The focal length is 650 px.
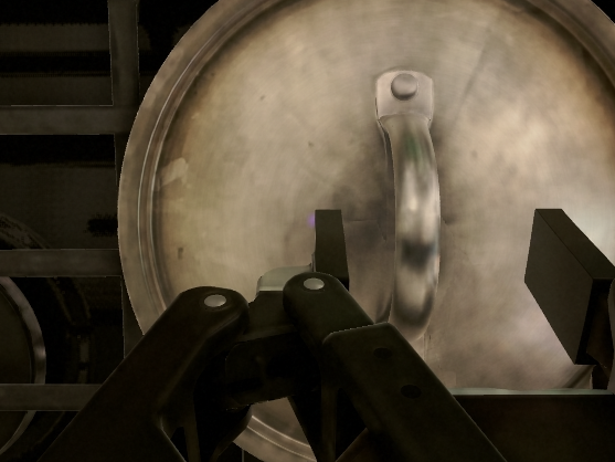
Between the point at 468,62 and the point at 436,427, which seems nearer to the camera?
the point at 436,427

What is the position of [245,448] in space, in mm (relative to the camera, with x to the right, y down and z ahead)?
(-22, 78, 236)

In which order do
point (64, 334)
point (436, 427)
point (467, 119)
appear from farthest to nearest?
point (64, 334) → point (467, 119) → point (436, 427)

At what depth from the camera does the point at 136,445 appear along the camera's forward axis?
0.282ft

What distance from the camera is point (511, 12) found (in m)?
0.223

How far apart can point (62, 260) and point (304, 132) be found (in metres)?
0.100

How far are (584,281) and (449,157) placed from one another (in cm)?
8.8

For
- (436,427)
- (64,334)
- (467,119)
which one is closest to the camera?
(436,427)

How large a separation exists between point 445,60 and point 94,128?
12.4 centimetres

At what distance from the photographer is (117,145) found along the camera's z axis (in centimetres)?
23.2

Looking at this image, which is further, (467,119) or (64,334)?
(64,334)

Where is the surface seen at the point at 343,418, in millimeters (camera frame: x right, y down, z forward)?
(6, 30, 104)

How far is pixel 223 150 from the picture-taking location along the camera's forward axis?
0.736ft

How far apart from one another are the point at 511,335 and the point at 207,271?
109 mm

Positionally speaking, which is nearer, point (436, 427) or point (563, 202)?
point (436, 427)

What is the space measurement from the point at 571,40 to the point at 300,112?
9.7 centimetres

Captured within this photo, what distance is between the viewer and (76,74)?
270mm

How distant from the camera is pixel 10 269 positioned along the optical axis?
23.7cm

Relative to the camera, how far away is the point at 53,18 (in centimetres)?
25.8

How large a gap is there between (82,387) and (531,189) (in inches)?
6.96

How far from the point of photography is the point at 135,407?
93mm

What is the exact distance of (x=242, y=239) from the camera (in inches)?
8.83

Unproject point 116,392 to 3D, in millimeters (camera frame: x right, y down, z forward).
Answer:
(-28, 24, 96)
